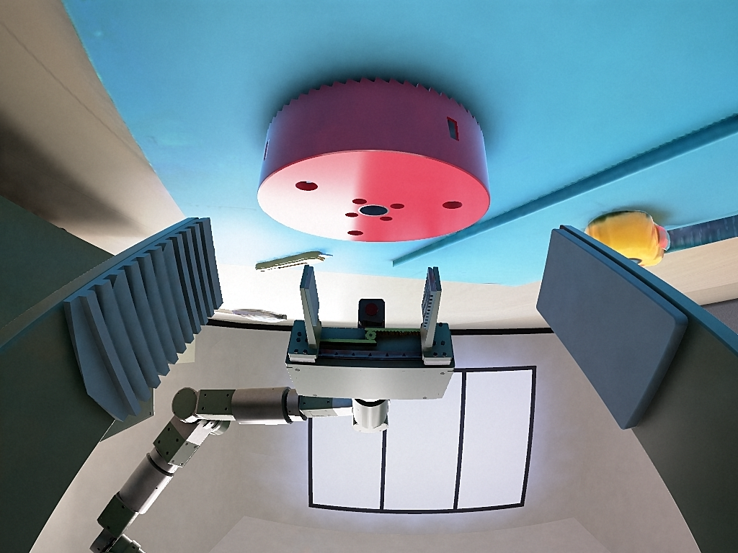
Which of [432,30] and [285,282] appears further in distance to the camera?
[285,282]

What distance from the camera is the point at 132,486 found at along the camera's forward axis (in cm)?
43.5

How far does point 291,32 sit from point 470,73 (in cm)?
6.8

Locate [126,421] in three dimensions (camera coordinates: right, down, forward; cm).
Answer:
(-27.2, 16.3, 29.0)

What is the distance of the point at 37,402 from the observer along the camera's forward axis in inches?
1.12

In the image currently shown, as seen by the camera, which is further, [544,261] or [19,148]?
[544,261]

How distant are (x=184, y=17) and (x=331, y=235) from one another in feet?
0.498

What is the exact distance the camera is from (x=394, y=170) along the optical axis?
12.6 centimetres

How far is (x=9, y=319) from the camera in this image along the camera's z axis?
0.133m

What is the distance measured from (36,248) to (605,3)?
33.5 cm

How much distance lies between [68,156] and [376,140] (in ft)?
0.820

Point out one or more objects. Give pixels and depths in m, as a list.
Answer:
- yellow utility knife (300, 261): 0.401 m
- red round hole saw (350, 145): 0.113 m

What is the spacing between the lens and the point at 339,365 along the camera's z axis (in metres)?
0.295

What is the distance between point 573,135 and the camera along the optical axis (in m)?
0.140

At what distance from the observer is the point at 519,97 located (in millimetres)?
121

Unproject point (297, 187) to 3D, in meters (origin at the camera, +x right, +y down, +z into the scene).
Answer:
(-0.031, -0.039, 0.143)

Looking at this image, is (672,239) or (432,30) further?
(672,239)

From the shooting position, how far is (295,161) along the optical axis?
0.394ft
